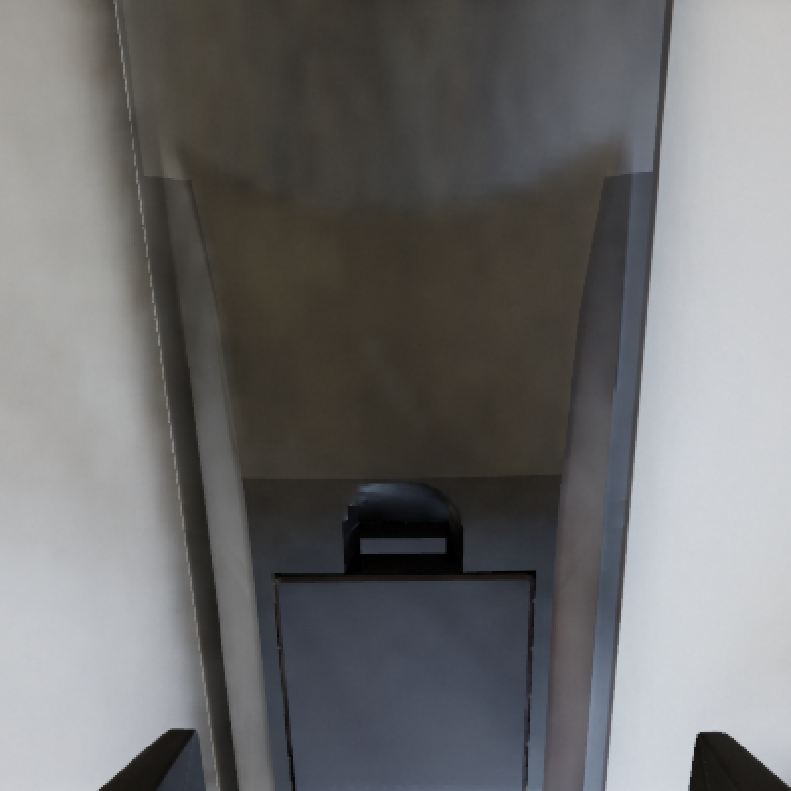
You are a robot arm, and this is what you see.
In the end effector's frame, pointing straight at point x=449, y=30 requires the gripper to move up.
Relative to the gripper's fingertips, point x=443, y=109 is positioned 0.0 cm to the left, 6.8 cm up and 0.7 cm forward.
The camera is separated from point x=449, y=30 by 8.0 cm.
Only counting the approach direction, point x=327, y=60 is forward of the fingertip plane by 0.7 cm.
